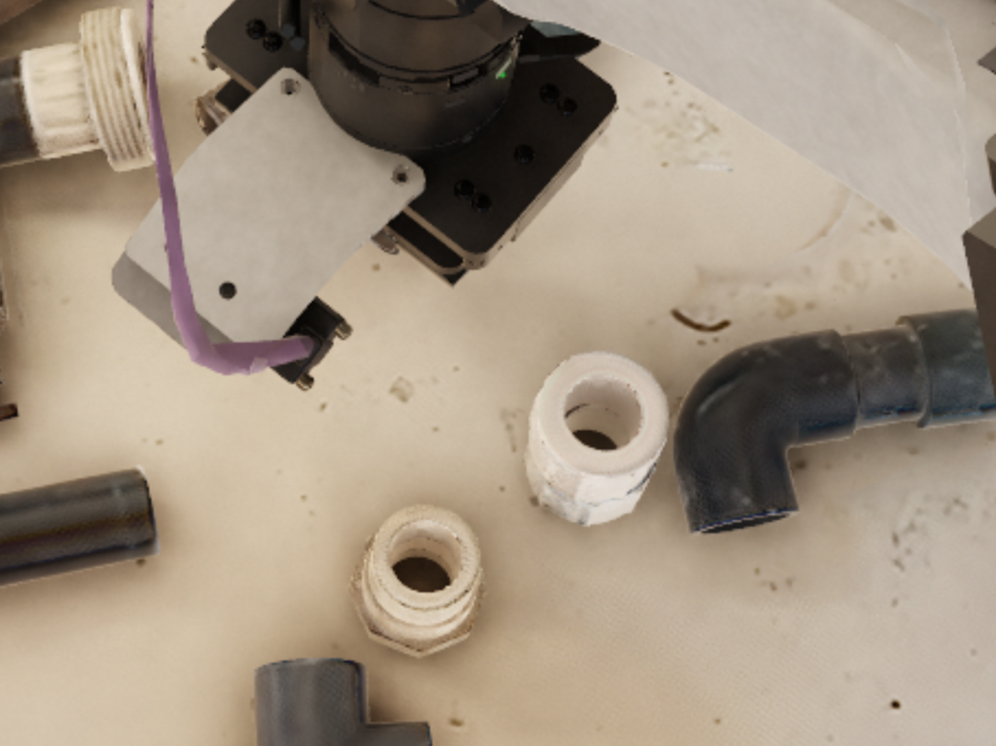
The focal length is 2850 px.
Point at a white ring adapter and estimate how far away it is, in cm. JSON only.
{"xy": [560, 455], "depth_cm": 82.1}
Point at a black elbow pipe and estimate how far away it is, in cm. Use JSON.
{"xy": [86, 77], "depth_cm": 87.3}
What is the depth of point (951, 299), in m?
0.899
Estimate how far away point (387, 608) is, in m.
0.833
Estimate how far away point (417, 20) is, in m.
0.701
